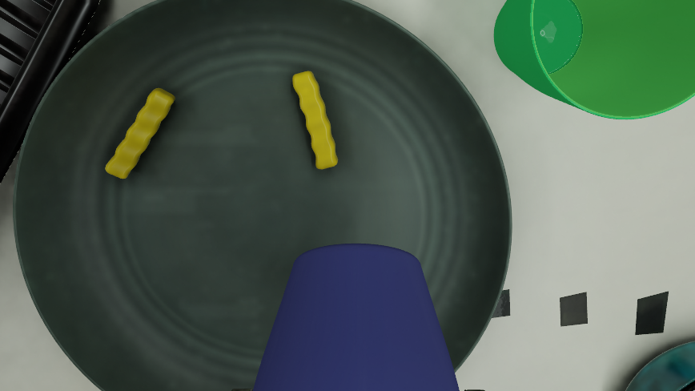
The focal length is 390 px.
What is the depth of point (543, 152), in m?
0.23
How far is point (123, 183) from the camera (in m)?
0.22
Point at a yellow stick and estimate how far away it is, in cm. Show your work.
Pixel: (129, 151)
Edge pixels: (114, 176), (166, 91)
Size in the image = √((166 − 114)² + (176 − 91)²) = 100 px
Actual size ≈ 5.3 cm
Depth = focal length × actual size ÷ size in the image = 390 × 5.3 ÷ 100 = 20.7 cm
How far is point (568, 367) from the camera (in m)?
0.26
